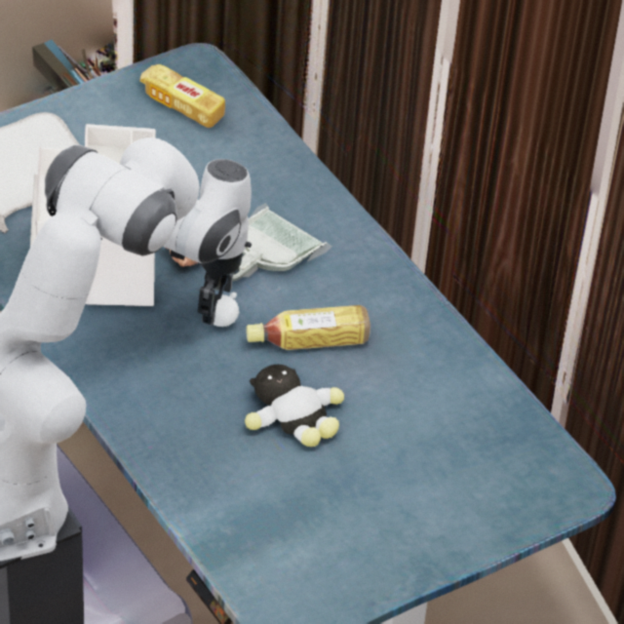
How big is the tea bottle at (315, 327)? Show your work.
Physical size: about 18.8 cm
Edge pixels: (264, 332), (370, 323)
Size in the image = sqrt((370 - 264)^2 + (332 - 323)^2) = 106 px
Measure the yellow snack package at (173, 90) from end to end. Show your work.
Physical size: about 19.0 cm
Edge pixels: (141, 73), (223, 116)
Size in the image = sqrt((223 - 141)^2 + (116 - 73)^2) = 93 px
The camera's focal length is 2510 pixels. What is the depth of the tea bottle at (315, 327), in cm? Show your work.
Depth = focal length * physical size / size in the image = 2510 * 18.8 / 106 = 445.2 cm
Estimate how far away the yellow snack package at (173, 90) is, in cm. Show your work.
Depth = focal length * physical size / size in the image = 2510 * 19.0 / 93 = 512.8 cm
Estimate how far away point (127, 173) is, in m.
3.848
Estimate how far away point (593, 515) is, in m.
4.255
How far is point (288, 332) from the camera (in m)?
4.435
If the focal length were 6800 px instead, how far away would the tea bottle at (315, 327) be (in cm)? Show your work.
Depth = focal length * physical size / size in the image = 6800 * 18.8 / 106 = 1206.0 cm
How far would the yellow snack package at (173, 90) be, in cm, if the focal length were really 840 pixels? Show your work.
Depth = focal length * physical size / size in the image = 840 * 19.0 / 93 = 171.6 cm
